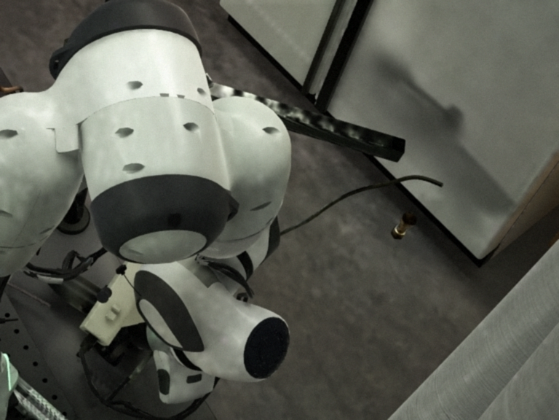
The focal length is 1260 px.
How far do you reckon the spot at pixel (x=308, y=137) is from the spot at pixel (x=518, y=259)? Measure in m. Approx. 0.55 m.
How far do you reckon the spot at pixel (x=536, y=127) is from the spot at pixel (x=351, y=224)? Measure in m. Approx. 0.57 m.
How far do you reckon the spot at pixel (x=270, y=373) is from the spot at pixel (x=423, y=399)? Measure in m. Approx. 0.54 m.
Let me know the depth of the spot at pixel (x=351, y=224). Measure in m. Approx. 2.79 m.
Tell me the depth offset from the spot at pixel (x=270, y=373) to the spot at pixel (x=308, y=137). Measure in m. Approx. 1.53 m.
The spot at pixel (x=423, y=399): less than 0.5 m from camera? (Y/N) N.
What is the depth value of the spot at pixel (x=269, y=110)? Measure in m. Approx. 1.06 m.
